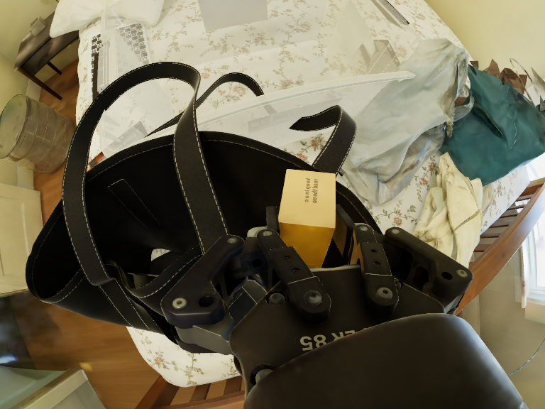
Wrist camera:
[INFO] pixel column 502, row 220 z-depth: 33.5 inches
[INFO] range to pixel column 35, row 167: 39.0 inches
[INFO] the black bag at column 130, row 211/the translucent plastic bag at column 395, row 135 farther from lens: the translucent plastic bag
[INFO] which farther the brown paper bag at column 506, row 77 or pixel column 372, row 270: the brown paper bag at column 506, row 77
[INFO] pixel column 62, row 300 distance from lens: 6.6 inches
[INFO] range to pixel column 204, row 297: 3.2 inches
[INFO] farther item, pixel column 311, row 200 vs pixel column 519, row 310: pixel column 519, row 310
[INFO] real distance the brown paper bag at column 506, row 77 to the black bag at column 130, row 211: 35.1 inches
